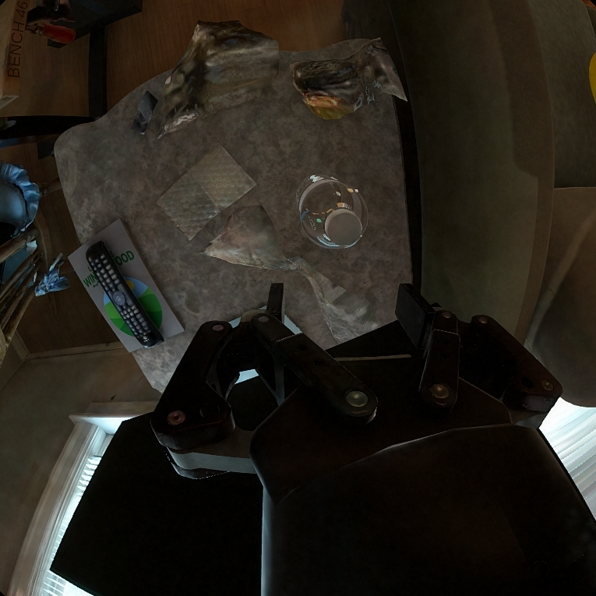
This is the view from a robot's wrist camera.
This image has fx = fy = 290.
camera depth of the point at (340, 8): 0.594 metres
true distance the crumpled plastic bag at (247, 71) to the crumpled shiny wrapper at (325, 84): 0.105 metres
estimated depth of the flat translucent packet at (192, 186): 0.369 metres
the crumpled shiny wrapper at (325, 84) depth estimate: 0.286 metres
